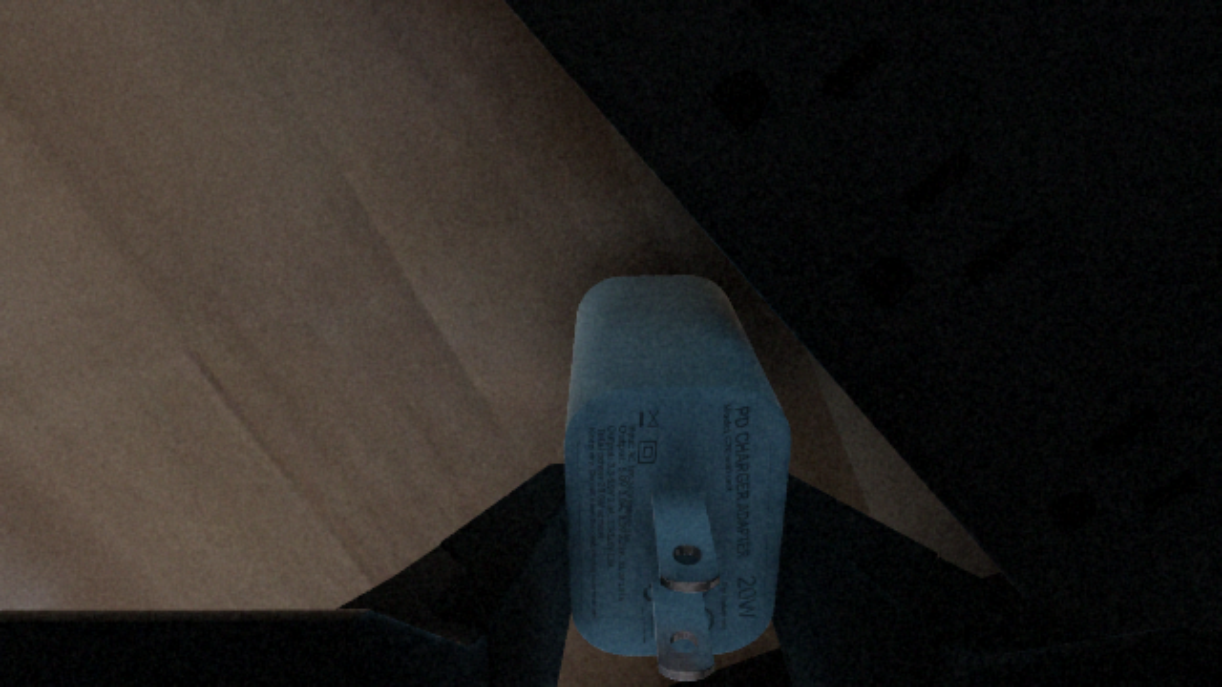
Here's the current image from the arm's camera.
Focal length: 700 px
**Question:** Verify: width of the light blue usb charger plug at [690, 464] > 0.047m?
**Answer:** no

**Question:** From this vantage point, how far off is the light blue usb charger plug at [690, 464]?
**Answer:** 0.086m

